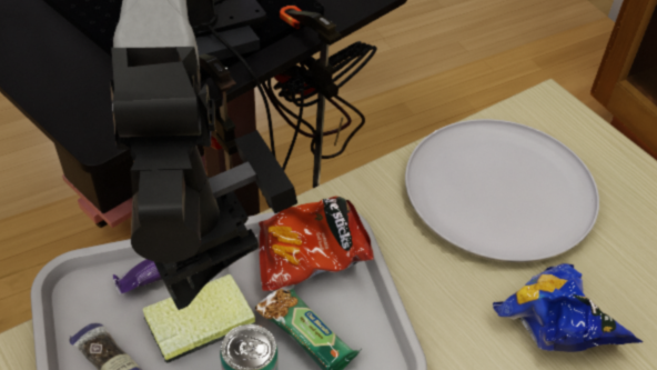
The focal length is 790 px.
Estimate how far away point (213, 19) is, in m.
1.104
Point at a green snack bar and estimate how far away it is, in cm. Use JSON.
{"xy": [331, 349], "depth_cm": 88.4}
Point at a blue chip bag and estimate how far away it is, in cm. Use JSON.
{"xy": [548, 303], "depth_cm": 91.7}
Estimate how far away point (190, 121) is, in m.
0.645
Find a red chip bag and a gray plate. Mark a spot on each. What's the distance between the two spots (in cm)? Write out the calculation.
Red chip bag: pixel (302, 232), depth ≈ 94.9 cm
Gray plate: pixel (519, 190), depth ≈ 109.5 cm
Offset in the image plane ≈ 29.7 cm
Depth offset = 109.5 - 94.9 = 14.6 cm
Straight-line distance = sqrt(offset in the image plane^2 + depth offset^2) = sqrt(29.7^2 + 14.6^2) = 33.1 cm
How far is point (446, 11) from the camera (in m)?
2.604
